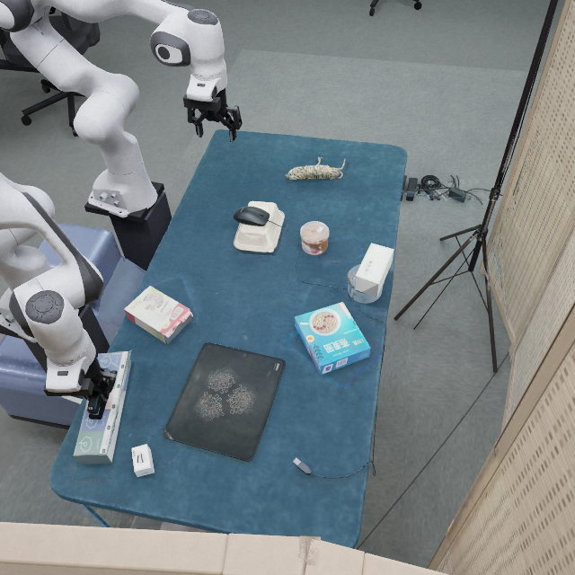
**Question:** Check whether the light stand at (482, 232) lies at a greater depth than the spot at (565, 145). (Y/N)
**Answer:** Y

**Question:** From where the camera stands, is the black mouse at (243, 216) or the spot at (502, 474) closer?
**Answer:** the spot at (502, 474)

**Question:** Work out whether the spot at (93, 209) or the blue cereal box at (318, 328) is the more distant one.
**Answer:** the spot at (93, 209)

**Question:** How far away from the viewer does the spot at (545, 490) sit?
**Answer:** 0.87 meters

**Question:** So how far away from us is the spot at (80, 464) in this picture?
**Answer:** 1.30 meters

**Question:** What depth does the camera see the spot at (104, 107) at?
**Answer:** 1.54 meters

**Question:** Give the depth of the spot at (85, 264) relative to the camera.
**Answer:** 1.15 meters

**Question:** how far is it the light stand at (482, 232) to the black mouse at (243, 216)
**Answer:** 1.08 meters

